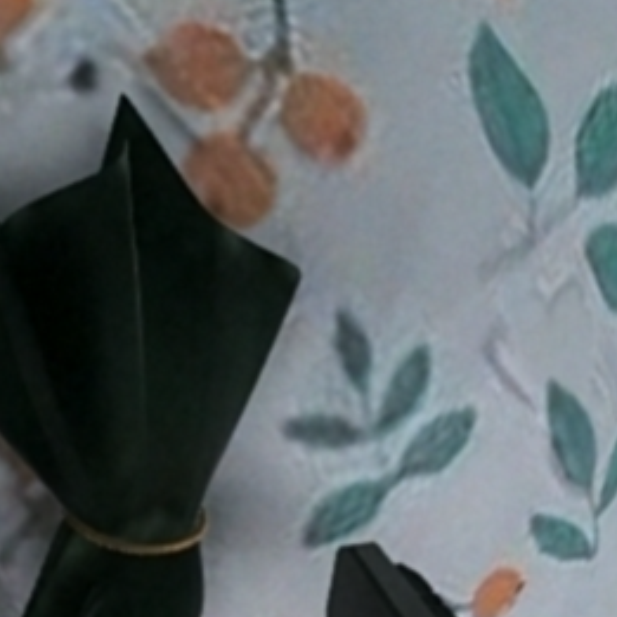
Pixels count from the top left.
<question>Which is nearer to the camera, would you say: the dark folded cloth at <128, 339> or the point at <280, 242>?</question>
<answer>Closer: the dark folded cloth at <128, 339></answer>
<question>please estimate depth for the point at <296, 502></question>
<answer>It's roughly 127 mm from the lens.</answer>
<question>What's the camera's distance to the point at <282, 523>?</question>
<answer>Around 126 mm.</answer>
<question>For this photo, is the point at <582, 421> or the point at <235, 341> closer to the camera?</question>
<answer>It's the point at <235, 341>.</answer>
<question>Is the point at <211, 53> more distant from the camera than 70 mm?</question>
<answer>Yep.</answer>
